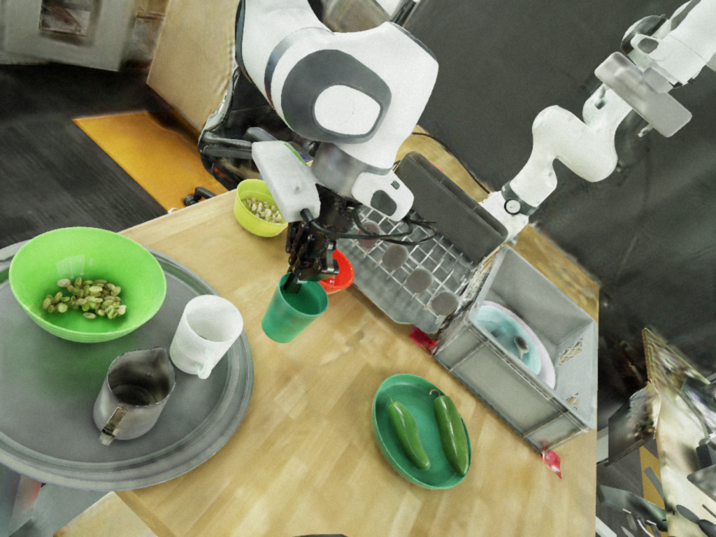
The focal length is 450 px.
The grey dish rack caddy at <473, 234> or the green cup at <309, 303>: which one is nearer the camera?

The green cup.

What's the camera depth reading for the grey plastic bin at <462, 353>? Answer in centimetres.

83.9 centimeters.

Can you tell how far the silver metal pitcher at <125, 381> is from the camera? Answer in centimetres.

51.9 centimeters.

